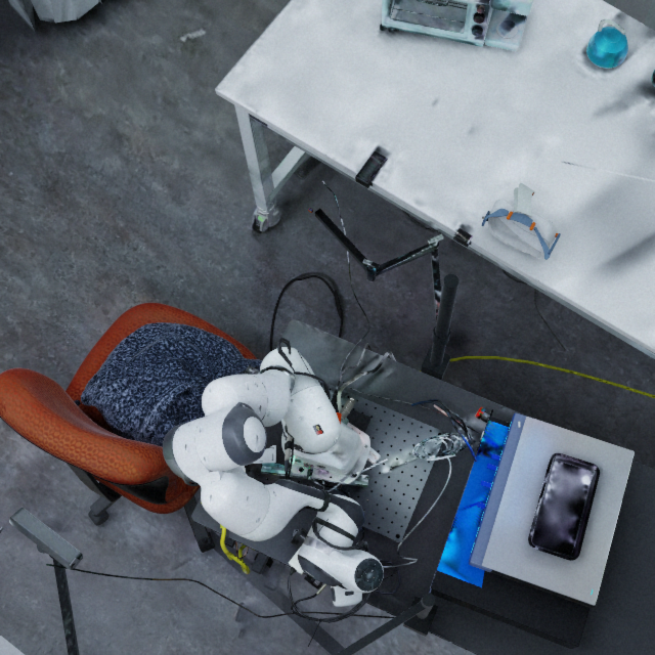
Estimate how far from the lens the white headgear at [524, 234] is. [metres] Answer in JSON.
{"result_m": 2.60}
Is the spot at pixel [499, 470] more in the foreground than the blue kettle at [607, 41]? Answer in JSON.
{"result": true}
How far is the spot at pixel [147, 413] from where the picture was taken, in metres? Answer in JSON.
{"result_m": 2.62}
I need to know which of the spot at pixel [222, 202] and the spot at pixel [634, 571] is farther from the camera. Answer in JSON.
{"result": "spot at pixel [222, 202]"}
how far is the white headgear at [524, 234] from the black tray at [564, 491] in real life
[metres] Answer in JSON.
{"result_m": 0.68}
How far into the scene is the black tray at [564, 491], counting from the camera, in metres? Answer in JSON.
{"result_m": 2.33}
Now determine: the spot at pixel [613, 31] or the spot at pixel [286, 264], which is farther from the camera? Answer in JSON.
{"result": "spot at pixel [286, 264]"}
